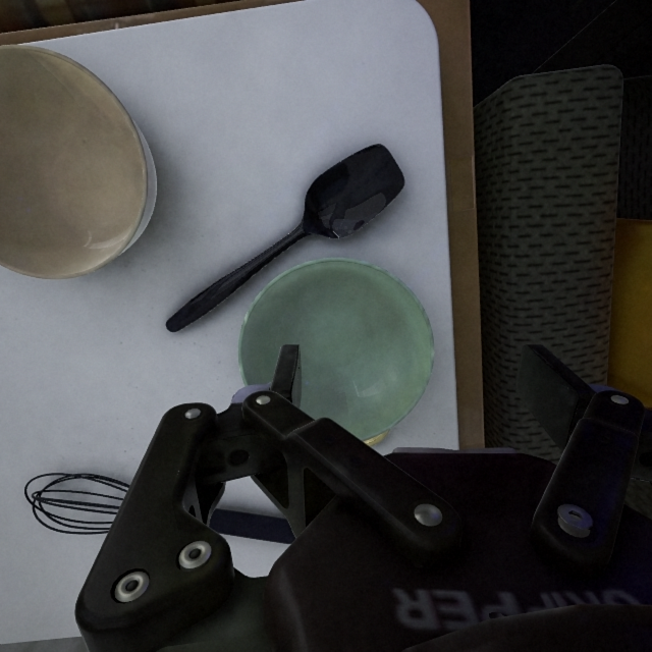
From the jaws, how far left or right is the black utensil at (351, 185) in cm? Answer: Close to 1.5 centimetres left.
Depth estimate for the black utensil at (351, 185), please. Give it in cm. Answer: I'd say 33.0 centimetres.
How far forward along the tool axis does the spot at pixel (71, 63) sit relative to the gripper's fingertips in cm? Answer: 14.4 centimetres forward.
How far forward is the spot at pixel (99, 472), measured from the fingertips along where the gripper points in cm? Answer: 16.4 centimetres ahead.
What distance lies between the spot at pixel (227, 499) and the tips of the gripper in cm? Answer: The spot at pixel (227, 499) is 33.4 centimetres away.
In the gripper's frame of reference, is the spot at pixel (99, 472) up or down from the jaws' axis, and how much in cm? Answer: A correction of 22.4 centimetres down.
